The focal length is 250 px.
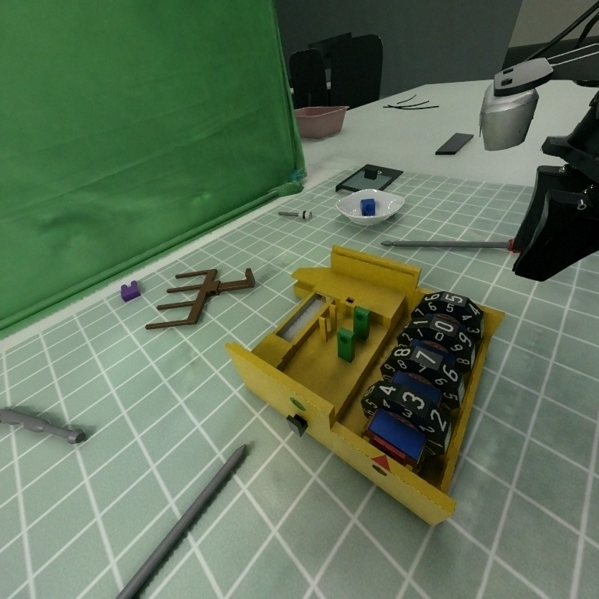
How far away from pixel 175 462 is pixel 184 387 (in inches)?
3.10

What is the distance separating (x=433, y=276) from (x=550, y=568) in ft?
0.990

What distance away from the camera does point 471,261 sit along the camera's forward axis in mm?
391

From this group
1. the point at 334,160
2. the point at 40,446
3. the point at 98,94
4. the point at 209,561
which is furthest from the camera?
the point at 334,160

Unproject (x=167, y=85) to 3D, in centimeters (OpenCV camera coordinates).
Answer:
(-23.1, -37.5, 44.2)

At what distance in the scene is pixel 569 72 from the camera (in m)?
0.137

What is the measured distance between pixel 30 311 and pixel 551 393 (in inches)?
28.31

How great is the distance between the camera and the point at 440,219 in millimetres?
495

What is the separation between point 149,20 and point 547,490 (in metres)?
0.744

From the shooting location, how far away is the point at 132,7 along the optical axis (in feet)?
1.235

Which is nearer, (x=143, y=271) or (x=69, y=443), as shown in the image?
(x=69, y=443)

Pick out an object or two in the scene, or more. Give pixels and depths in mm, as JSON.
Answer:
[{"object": "white square dish", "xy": [349, 204], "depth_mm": 554}, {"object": "dial", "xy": [431, 334], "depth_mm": 228}, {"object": "long thin rod", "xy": [157, 554], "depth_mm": 181}, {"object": "cover", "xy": [370, 176], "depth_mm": 667}]

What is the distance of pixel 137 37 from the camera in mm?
392

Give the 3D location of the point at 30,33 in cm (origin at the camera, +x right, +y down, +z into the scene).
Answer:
(-34.4, -34.0, 32.3)

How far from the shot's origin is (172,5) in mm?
406

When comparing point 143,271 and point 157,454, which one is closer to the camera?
point 157,454

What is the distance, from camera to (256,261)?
0.467 m

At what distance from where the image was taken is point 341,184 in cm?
65.5
